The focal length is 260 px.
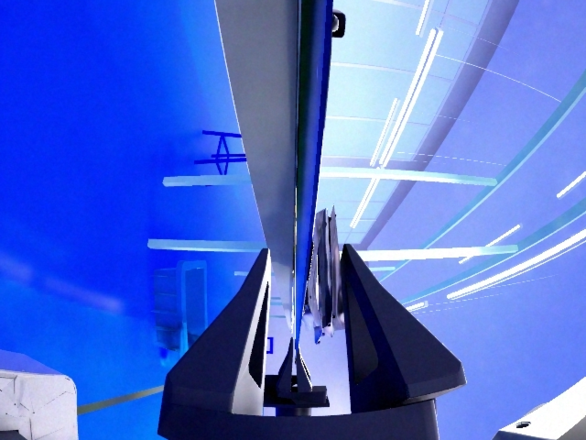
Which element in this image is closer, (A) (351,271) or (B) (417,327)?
(B) (417,327)

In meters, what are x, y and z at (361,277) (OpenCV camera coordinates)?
(0.025, 0.021, 0.093)

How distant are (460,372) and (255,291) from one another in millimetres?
70

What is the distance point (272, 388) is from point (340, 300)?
17.50 inches

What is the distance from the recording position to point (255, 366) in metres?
0.10

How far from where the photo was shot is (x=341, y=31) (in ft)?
0.31

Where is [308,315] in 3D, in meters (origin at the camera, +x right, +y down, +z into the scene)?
(0.044, 0.276, 0.728)

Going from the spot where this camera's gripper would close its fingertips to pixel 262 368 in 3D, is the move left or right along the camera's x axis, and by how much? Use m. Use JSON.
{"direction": "left", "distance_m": 0.019}

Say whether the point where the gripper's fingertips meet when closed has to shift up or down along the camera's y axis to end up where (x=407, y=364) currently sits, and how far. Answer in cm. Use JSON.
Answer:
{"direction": "down", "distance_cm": 2.1}

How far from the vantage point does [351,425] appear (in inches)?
1.85

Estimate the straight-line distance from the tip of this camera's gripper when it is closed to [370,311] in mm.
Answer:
51

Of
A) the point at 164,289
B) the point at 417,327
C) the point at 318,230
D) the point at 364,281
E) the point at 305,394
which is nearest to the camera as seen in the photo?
the point at 417,327

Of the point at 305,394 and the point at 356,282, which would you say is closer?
the point at 356,282

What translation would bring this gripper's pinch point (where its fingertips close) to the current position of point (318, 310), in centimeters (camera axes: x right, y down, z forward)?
(6.7, 24.5, 60.6)

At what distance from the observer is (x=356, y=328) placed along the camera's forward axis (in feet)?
0.34

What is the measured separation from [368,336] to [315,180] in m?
0.08

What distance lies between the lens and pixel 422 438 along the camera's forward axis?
0.04 m

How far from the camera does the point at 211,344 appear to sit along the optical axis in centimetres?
6.7

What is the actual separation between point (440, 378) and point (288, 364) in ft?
1.09

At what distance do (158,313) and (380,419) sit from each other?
4.874 feet

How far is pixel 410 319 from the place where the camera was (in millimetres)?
71

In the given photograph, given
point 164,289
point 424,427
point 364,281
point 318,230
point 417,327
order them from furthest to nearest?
1. point 164,289
2. point 318,230
3. point 364,281
4. point 417,327
5. point 424,427

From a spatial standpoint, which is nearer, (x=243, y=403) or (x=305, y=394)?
(x=243, y=403)

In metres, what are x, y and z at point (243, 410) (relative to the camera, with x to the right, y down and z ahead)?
(-0.014, 0.054, 0.061)

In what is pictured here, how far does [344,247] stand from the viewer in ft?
0.39

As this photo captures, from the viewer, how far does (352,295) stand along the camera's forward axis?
0.11 m
